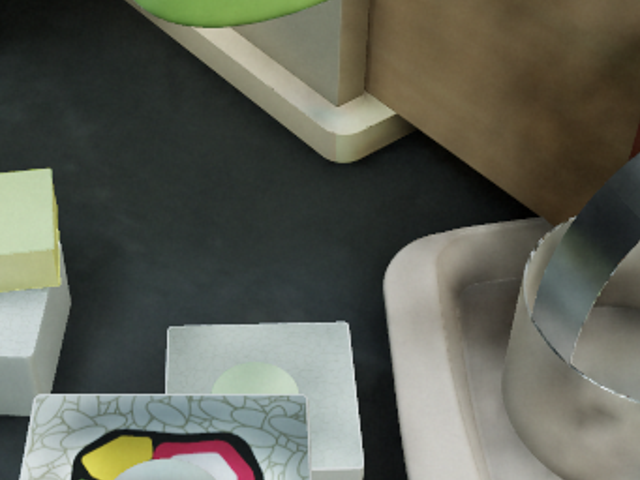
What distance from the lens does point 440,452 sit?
23.5 centimetres

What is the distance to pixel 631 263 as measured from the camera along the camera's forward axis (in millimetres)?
268

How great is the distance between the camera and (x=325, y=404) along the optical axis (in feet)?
0.75

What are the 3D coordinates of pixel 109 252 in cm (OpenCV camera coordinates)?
(-5.3, 0.3, 29.0)

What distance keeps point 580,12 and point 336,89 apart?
0.271 ft

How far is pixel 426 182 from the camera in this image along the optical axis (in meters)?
0.31

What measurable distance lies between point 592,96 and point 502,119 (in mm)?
31

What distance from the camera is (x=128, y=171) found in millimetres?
312

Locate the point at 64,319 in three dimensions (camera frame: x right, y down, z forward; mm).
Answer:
(-59, 19, 269)

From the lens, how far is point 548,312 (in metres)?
0.23

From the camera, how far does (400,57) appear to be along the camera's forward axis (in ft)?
0.99

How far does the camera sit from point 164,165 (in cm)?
31.4

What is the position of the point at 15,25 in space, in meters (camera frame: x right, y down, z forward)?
(-0.095, -0.067, 0.361)

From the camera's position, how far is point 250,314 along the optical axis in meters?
0.28

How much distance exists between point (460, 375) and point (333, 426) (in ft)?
0.14
